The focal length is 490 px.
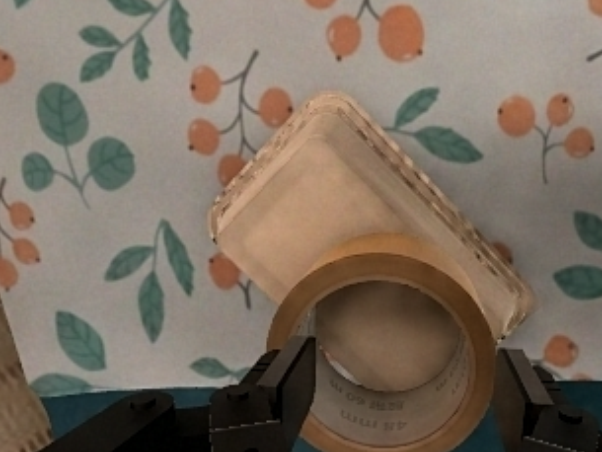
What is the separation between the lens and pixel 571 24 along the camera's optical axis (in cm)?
25.0

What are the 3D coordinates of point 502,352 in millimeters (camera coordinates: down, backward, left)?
(37, -131, -60)

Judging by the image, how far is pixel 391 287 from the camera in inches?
9.67

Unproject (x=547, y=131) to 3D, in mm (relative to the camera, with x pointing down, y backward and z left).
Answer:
(-54, -260, -143)

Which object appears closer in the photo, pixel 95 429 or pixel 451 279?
pixel 95 429

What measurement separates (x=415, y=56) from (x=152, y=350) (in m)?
0.248

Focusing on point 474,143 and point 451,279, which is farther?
point 474,143

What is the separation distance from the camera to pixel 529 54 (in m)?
0.257

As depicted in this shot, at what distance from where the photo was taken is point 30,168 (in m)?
0.342

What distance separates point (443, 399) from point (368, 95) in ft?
0.562

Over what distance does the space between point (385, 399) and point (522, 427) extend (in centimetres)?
14.8

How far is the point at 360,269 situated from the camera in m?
0.196

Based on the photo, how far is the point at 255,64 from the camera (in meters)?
0.297

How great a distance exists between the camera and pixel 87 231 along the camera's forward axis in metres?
0.340

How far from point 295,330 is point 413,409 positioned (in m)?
0.077

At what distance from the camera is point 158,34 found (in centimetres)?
30.8
